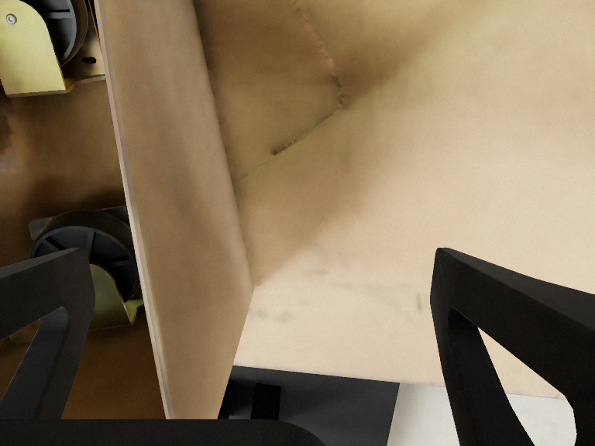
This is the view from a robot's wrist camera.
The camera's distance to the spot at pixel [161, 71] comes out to 7 inches.
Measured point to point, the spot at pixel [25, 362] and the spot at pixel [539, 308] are 4 inches apart.
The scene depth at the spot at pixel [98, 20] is 6 inches.
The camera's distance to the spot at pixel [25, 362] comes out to 4 inches.
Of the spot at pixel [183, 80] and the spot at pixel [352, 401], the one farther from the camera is the spot at pixel [352, 401].
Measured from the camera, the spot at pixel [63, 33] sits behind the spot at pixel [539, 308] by 7 inches.
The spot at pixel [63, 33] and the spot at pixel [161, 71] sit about 3 inches from each other.
